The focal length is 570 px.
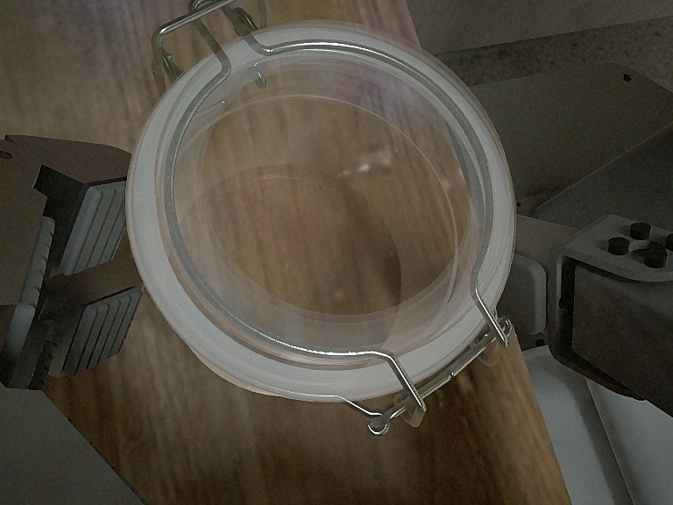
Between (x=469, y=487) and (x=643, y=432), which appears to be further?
(x=643, y=432)

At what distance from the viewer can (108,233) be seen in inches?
4.69

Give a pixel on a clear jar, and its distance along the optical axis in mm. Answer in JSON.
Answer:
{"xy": [364, 262], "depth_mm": 102}

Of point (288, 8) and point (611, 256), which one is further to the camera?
point (288, 8)

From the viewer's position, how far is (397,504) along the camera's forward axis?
0.18m

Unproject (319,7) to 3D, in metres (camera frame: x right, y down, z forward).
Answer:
(-0.007, -0.098, 0.227)

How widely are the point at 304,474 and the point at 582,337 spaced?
3.90 inches

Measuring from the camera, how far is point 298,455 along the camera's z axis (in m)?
0.18

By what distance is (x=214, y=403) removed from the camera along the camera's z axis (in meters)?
0.18

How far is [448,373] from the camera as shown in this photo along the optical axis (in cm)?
11.6

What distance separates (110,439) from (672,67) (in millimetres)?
1588

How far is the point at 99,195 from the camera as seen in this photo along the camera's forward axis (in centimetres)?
10.8

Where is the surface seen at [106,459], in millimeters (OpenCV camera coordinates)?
(-25, 22, 60)

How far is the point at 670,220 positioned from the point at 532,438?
16.29 inches

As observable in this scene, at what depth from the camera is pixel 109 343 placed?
0.14 m

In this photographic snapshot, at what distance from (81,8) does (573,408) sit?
474mm

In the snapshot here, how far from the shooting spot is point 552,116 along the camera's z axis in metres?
0.79

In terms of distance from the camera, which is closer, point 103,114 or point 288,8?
point 103,114
